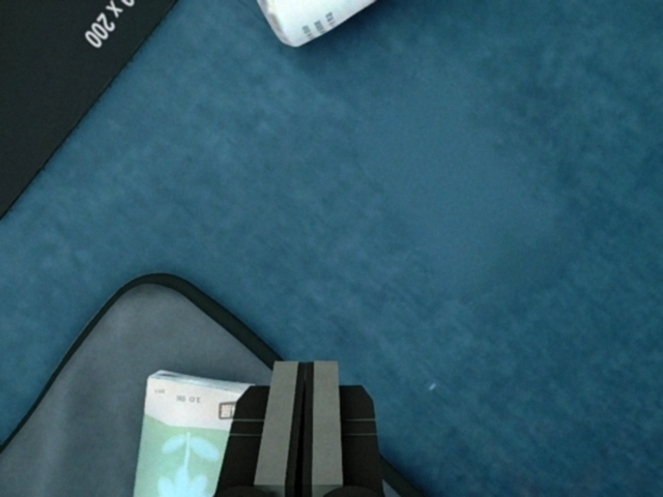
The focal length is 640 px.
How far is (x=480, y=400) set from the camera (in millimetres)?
312

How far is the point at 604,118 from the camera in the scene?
0.305 m

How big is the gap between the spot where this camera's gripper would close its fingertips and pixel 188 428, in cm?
19.7

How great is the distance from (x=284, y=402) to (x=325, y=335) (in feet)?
0.676

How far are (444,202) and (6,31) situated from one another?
27.0cm

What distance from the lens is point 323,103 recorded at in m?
0.334

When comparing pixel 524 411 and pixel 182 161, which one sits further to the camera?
pixel 182 161

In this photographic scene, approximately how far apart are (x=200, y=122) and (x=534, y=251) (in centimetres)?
18.6

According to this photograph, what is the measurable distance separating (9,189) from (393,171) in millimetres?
219

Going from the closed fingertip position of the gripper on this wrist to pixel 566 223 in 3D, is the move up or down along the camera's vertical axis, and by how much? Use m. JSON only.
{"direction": "up", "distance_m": 0.048}

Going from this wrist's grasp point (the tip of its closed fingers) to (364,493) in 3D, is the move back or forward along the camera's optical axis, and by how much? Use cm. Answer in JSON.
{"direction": "back", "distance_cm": 3.5}

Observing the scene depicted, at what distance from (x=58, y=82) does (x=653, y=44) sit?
0.311 metres

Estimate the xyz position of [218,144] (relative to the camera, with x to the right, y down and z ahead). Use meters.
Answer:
(-0.061, -0.056, 0.346)

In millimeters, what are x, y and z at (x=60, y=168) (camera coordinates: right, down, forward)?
(-154, -45, 365)

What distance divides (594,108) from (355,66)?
118 mm

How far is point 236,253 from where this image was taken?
1.119 ft

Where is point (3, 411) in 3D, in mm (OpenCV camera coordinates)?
(-187, 93, 367)

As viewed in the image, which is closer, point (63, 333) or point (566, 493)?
point (566, 493)

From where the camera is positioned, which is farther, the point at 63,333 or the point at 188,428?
the point at 63,333

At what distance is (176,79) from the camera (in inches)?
13.87

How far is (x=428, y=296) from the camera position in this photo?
31.9cm

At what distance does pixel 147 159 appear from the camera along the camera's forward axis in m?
0.354

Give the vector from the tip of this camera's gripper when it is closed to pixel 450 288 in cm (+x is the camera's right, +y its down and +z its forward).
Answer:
(6.4, -1.6, 18.0)

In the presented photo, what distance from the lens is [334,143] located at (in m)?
0.332

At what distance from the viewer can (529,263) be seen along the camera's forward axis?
30.9 cm
